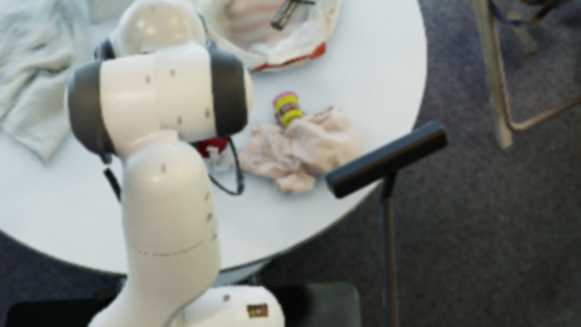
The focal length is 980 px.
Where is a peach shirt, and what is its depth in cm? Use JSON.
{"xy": [300, 155], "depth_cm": 179.3}
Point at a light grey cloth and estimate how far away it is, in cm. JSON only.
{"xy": [27, 49], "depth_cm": 187.8}
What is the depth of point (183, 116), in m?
1.123
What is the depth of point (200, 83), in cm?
112.6
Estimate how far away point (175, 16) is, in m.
1.194
